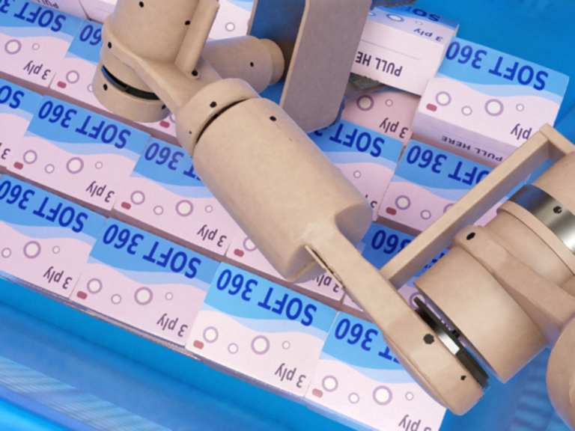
> From the camera's viewpoint, is the tissue pack @ (52, 231) closer in than the point at (46, 322)? Return a boolean.
true
> Which is nearer in depth, the point at (553, 25) or the point at (527, 391)?
the point at (527, 391)
> At what distance from the camera does the point at (345, 402) appear? Use metres.
0.784 m
> How much distance lies between the tissue pack @ (52, 231) and the point at (527, 391), point to point? Use metres.
0.472 m
> I'd like the distance from the camera to the point at (234, 370). Use metres.
0.797 m
